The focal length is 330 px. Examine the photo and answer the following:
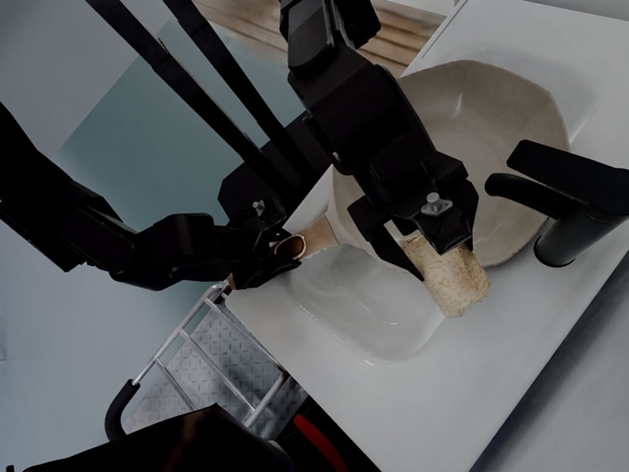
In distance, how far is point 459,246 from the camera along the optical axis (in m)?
0.33

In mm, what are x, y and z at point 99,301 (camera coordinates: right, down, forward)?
(-1136, 346, 1760)

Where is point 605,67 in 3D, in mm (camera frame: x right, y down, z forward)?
(416, -241, 477)

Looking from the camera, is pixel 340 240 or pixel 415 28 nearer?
pixel 340 240

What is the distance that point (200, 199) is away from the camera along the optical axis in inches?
68.69

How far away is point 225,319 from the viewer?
3.735 feet

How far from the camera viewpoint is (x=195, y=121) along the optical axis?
1.96 metres

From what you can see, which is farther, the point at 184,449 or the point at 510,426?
the point at 510,426

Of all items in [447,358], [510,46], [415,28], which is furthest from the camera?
[415,28]

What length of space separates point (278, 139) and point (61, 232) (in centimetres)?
61.2

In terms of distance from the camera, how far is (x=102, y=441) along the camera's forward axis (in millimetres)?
1480

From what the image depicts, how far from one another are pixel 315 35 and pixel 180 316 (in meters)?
1.50

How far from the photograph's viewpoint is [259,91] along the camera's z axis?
1.85 metres

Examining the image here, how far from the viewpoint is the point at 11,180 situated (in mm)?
491

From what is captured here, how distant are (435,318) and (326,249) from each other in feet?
0.73

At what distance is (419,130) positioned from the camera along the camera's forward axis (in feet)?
0.85

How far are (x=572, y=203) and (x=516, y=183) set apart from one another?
2.20 inches
